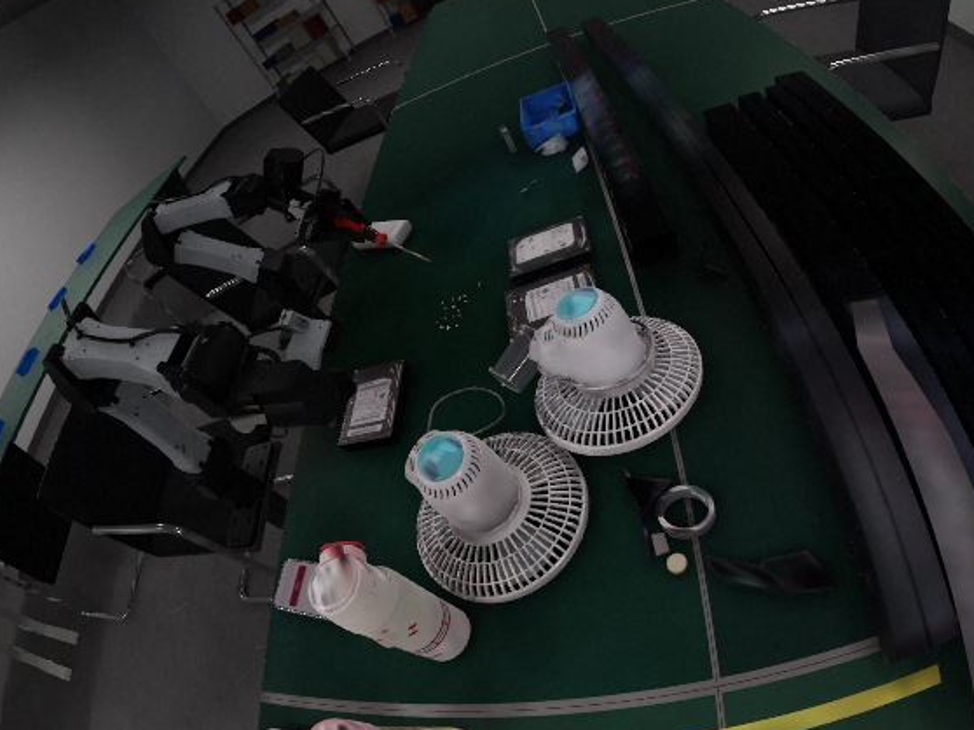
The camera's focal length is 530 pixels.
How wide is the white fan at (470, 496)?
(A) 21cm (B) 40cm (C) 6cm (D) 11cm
(A) 21cm
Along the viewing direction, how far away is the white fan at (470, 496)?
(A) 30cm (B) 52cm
(B) 52cm
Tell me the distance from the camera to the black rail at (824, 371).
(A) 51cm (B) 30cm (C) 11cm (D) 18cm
(A) 51cm
